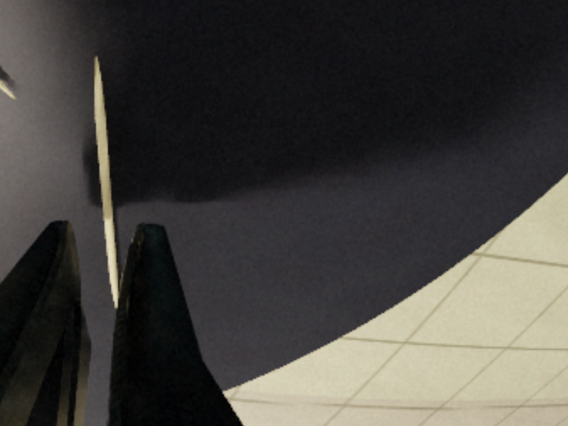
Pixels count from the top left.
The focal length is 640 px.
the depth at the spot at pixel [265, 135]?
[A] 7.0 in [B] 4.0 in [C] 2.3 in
B
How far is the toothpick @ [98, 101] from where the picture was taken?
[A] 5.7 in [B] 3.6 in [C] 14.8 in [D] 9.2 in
B
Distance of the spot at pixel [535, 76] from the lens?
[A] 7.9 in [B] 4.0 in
B
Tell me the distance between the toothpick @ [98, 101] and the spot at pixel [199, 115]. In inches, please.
0.6 in.
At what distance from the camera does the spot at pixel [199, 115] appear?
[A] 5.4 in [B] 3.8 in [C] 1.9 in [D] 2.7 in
B
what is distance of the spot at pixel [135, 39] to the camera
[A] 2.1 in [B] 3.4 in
B
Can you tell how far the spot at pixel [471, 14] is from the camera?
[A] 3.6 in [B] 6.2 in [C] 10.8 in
A
